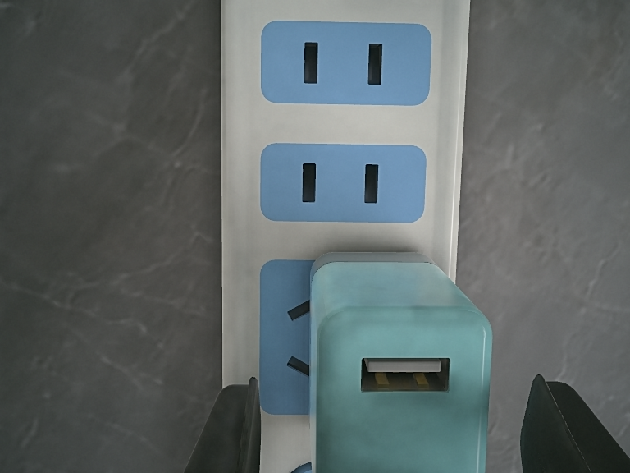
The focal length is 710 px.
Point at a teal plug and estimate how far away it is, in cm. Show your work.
Location: (397, 360)
Endpoints: (309, 362), (491, 362)
Apparent size = 491 - 309 = 182 px
Physical size: about 2.9 cm
Depth = focal length * physical size / apparent size = 710 * 2.9 / 182 = 11.3 cm
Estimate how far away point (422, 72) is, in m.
0.143
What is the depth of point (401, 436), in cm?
10.7
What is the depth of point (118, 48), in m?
0.169
